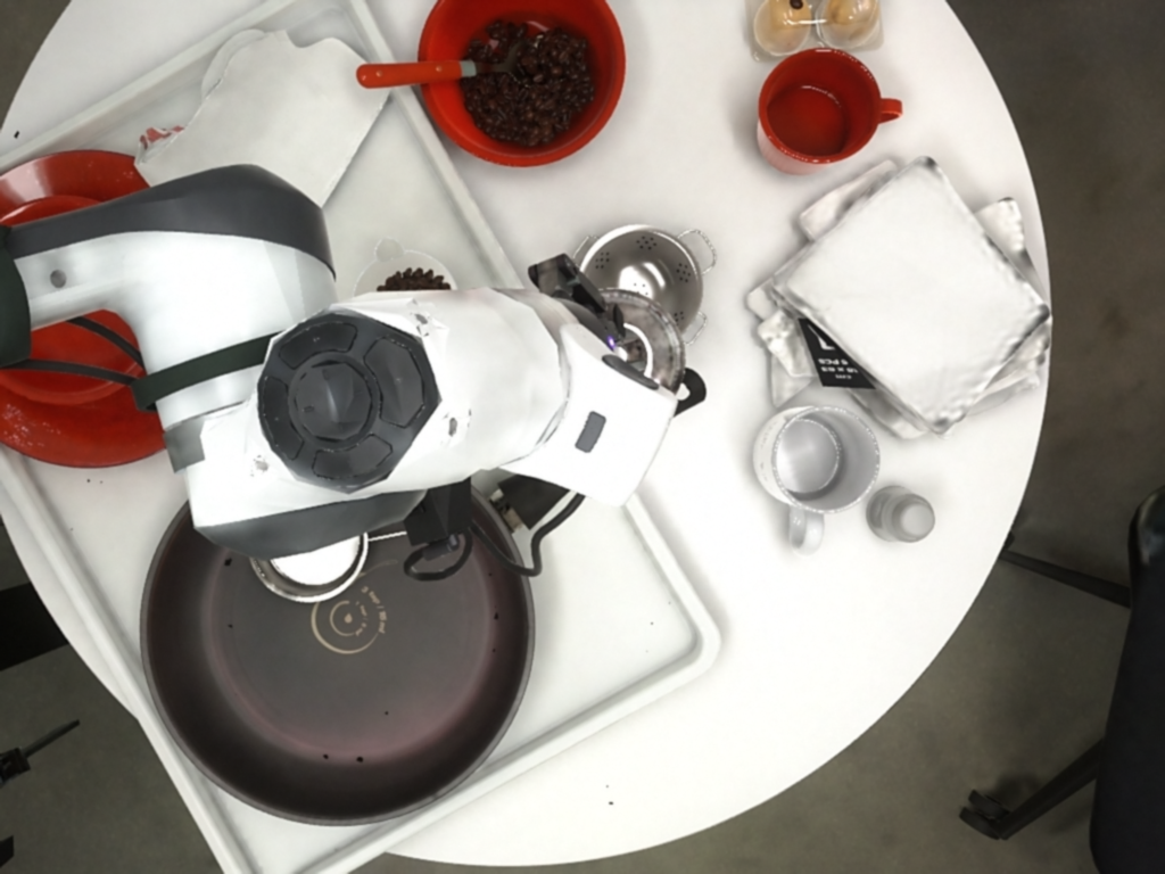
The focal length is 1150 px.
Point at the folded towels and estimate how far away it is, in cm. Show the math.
Pixel: (898, 311)
Edge pixels: (844, 213), (995, 373)
Size in the image = sqrt((995 - 844)^2 + (373 - 213)^2) = 220 px
Physical size: about 17.0 cm
Depth = focal length * physical size / size in the image = 1150 * 17.0 / 220 = 88.9 cm
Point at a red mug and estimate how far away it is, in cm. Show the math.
Pixel: (795, 108)
Edge pixels: (762, 154), (866, 67)
Size in the image = sqrt((866 - 762)^2 + (154 - 67)^2) = 136 px
Physical size: about 10.6 cm
Depth = focal length * physical size / size in the image = 1150 * 10.6 / 136 = 89.6 cm
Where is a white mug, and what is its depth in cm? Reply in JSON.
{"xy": [817, 439], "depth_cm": 95.6}
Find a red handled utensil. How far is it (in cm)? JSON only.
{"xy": [424, 73], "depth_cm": 88.8}
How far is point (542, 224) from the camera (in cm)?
96.0
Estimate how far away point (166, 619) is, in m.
0.926
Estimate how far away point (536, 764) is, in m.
0.935
